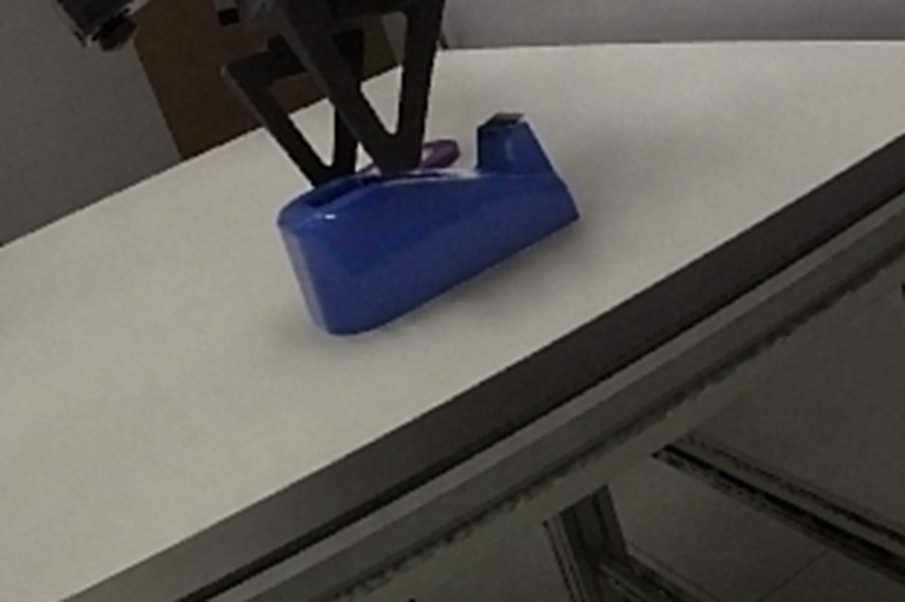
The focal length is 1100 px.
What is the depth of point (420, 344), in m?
0.40
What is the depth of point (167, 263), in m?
0.67
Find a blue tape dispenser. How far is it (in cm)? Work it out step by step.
Pixel: (446, 237)
Opposite edges: (297, 283), (546, 158)
Span in the image = √((546 − 297)² + (283 − 158)²) = 279 px
Real span ≈ 11.8 cm
Depth = focal length × real span / span in the image = 1100 × 11.8 / 279 = 46.5 cm
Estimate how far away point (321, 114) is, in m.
0.98
